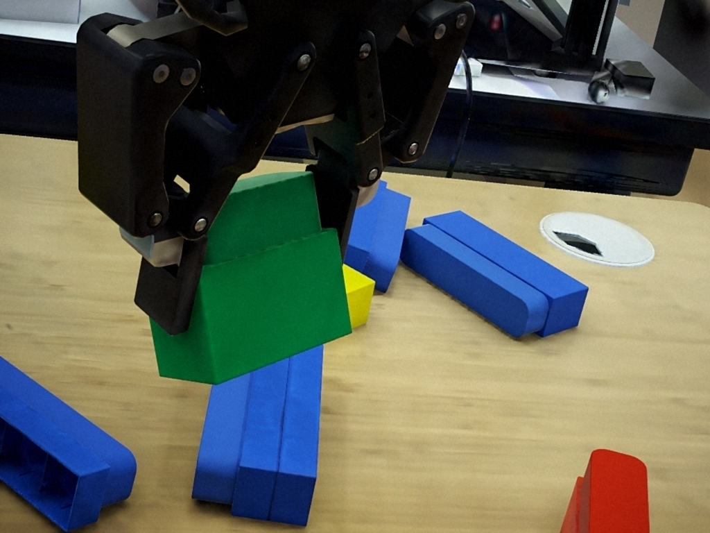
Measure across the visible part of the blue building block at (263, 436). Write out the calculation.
Real size ≈ 1.9 cm
Edges: (244, 434), (281, 439)
Size in the image = √((281 - 244)² + (439 - 434)²) = 37 px
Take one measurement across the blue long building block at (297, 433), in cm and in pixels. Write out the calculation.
Real size ≈ 1.9 cm
Edges: (282, 431), (318, 436)
Size in the image = √((318 - 282)² + (436 - 431)²) = 36 px
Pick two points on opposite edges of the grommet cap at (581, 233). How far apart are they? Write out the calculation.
Real size ≈ 8.9 cm
Edges: (543, 222), (651, 253)
Size in the image = √((651 - 543)² + (253 - 222)²) = 112 px
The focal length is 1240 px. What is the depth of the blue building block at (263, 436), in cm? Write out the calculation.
Depth = focal length · real size / size in the image = 1240 · 1.9 / 37 = 63.7 cm
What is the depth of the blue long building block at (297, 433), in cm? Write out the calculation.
Depth = focal length · real size / size in the image = 1240 · 1.9 / 36 = 65.4 cm
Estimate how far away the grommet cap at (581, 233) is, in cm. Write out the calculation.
Depth = focal length · real size / size in the image = 1240 · 8.9 / 112 = 98.5 cm
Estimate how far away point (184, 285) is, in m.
0.39
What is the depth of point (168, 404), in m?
0.69
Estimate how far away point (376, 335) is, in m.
0.80
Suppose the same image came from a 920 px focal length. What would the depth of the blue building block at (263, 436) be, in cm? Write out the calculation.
Depth = focal length · real size / size in the image = 920 · 1.9 / 37 = 47.2 cm
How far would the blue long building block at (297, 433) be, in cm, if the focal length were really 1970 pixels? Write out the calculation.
Depth = focal length · real size / size in the image = 1970 · 1.9 / 36 = 104.0 cm
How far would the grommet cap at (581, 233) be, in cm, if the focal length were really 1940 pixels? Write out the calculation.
Depth = focal length · real size / size in the image = 1940 · 8.9 / 112 = 154.2 cm
